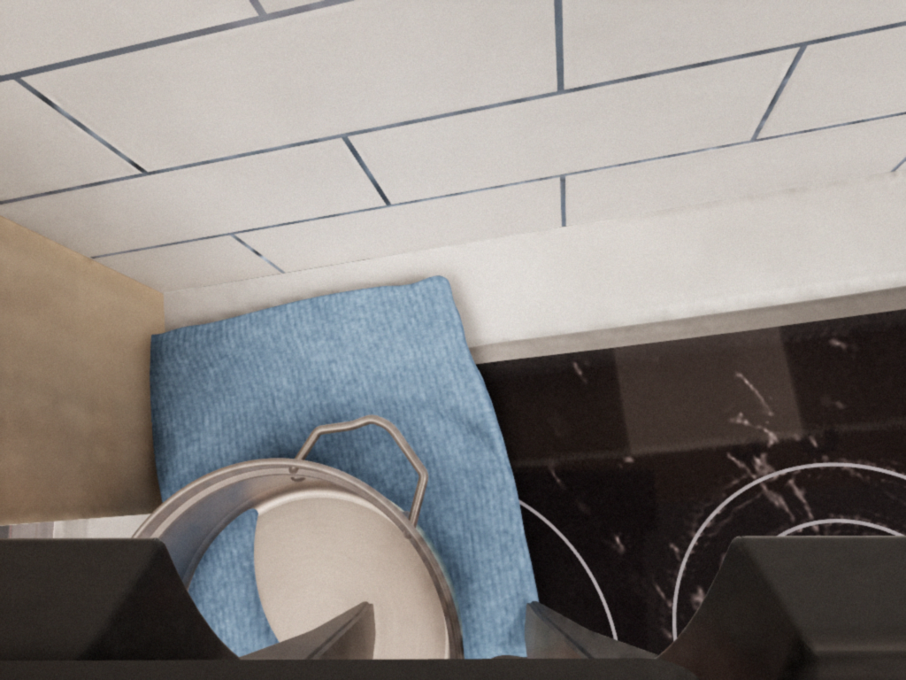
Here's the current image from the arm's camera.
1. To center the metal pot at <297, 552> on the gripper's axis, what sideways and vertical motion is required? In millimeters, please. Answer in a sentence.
To line the gripper up with the metal pot at <297, 552> in its own frame, it should move 46 mm to the left and 13 mm down.
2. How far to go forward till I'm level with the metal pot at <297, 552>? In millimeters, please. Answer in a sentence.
The approach depth from the fingertips to the metal pot at <297, 552> is about 34 mm.
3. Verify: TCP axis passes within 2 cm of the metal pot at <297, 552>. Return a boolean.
False
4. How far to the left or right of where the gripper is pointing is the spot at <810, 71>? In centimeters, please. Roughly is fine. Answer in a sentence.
The TCP must translate sideways to align with the spot at <810, 71>, by 8 cm to the right.
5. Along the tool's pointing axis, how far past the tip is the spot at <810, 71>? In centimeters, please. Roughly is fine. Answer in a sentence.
The approach-axis offset between the TCP and the spot at <810, 71> is 4 cm.
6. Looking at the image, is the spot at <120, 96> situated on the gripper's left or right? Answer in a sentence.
In the photo, the spot at <120, 96> is found to the left of the gripper.
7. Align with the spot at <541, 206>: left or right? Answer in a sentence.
With the gripper as reference, the spot at <541, 206> sits to the right.
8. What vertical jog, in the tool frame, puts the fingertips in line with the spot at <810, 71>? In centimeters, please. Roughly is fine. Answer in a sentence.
For the arm to point straight at the spot at <810, 71>, its up/down shift in the gripper's frame is 12 cm up.
